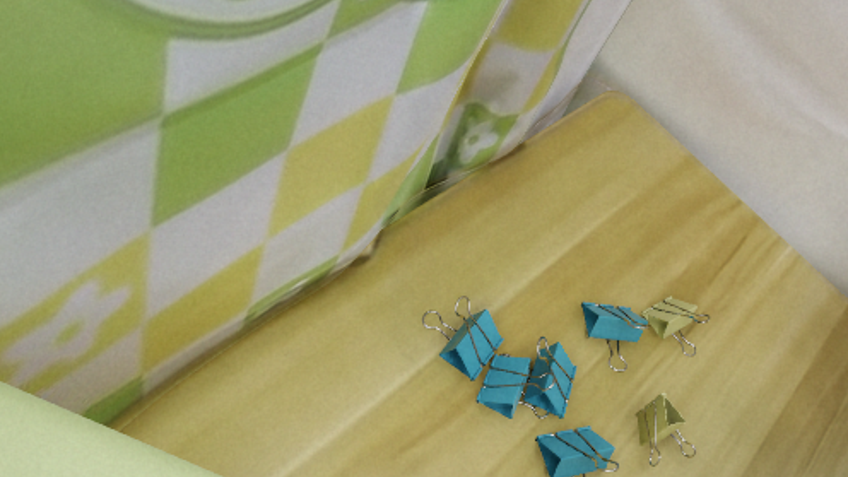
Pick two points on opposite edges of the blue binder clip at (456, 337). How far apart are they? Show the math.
True size ≈ 4.2 cm
Edge pixels: (441, 357), (476, 312)
Apparent size = √((476 - 441)² + (357 - 312)²) = 57 px
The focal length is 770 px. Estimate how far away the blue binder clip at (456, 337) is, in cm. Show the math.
Distance from the camera = focal length × true size / apparent size = 770 × 4.2 / 57 = 56.7 cm
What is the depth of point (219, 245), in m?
0.356
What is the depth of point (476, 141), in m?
0.616
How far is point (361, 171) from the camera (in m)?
0.430
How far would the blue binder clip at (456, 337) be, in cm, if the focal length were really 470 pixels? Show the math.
Distance from the camera = focal length × true size / apparent size = 470 × 4.2 / 57 = 34.6 cm
